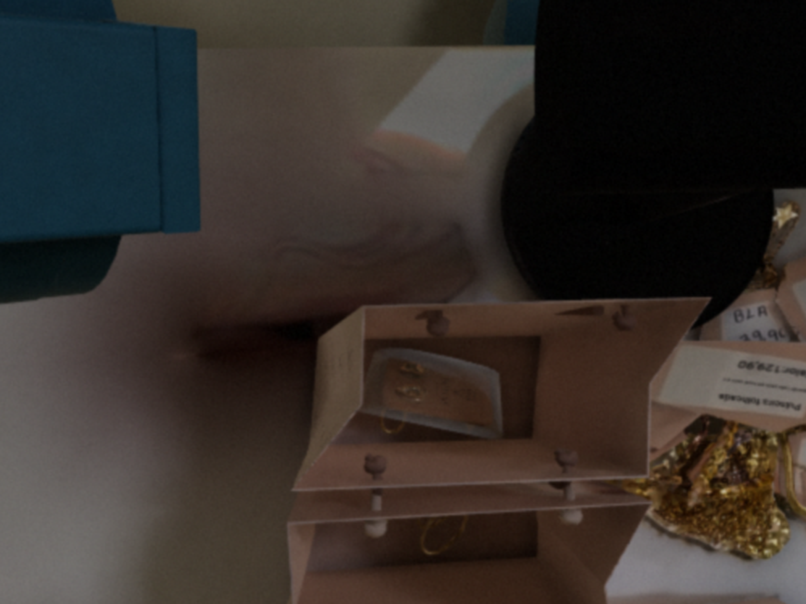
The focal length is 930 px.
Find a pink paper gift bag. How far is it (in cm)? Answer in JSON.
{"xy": [566, 380], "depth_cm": 34.2}
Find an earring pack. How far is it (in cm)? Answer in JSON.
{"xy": [467, 399], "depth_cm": 36.1}
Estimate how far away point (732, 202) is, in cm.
39.5
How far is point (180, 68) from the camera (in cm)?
14.1
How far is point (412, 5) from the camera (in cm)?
114.5
